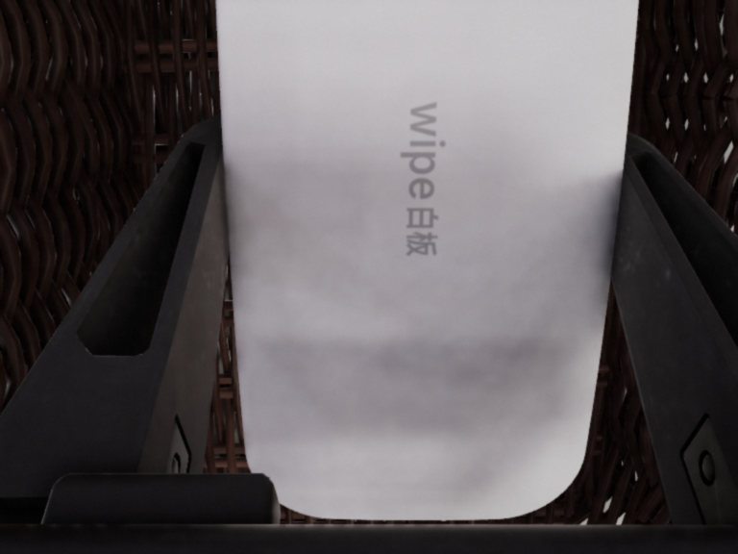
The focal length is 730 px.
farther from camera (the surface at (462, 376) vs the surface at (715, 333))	the surface at (462, 376)
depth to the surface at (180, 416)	8.3cm
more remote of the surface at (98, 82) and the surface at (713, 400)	the surface at (98, 82)
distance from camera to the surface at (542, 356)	11.9cm
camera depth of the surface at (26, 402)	7.4cm
